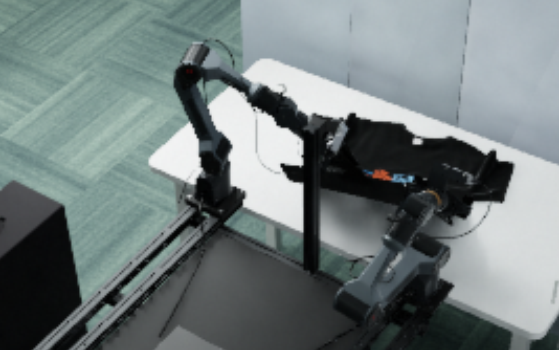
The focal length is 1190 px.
the spot at (x=72, y=139) vs the spot at (x=256, y=260), which is further away
The spot at (x=72, y=139).

the spot at (x=430, y=34) vs the spot at (x=243, y=229), which is further away
The spot at (x=243, y=229).

How far does the spot at (x=444, y=279) lie from the point of view of this shot?
Roughly 3.0m.

Could you estimate how far the spot at (x=214, y=304) is from the camera?
Roughly 2.9m.

What distance separates the spot at (x=327, y=348) from the camera?
Roughly 2.8m.

Tell me the distance between the spot at (x=243, y=229) and the spot at (x=214, y=304).
Roughly 1.3m.

Distance of the spot at (x=444, y=279) relative to the spot at (x=327, y=348)?
Roughly 0.4m.

